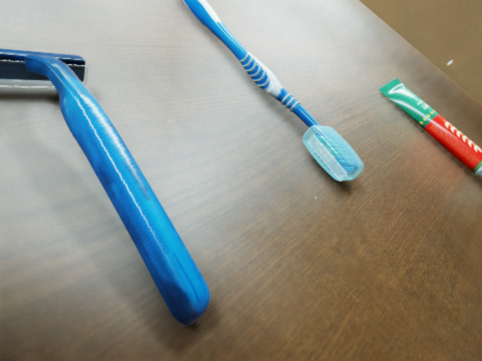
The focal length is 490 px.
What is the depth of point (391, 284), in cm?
23.2
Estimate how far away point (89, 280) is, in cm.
13.8
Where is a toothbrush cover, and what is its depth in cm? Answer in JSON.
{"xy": [351, 166], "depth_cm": 27.0}
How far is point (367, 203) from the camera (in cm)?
28.2
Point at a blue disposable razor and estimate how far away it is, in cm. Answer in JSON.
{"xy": [81, 114], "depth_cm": 16.0}
